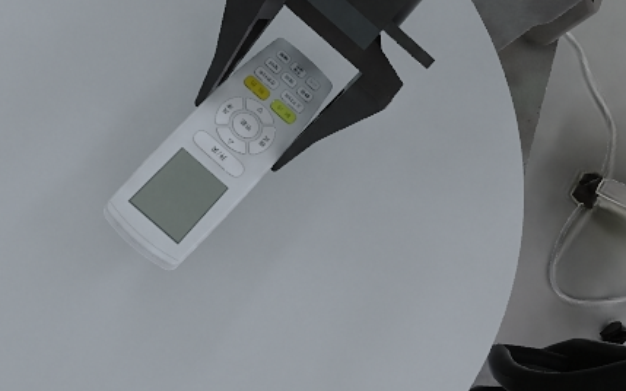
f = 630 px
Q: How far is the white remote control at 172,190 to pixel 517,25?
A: 606 mm
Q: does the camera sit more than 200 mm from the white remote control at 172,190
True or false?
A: true
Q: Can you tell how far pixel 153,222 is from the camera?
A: 306 mm
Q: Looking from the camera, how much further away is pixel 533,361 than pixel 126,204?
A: 402 mm
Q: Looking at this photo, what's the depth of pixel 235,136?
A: 340 mm
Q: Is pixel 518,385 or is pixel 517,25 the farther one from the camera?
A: pixel 517,25
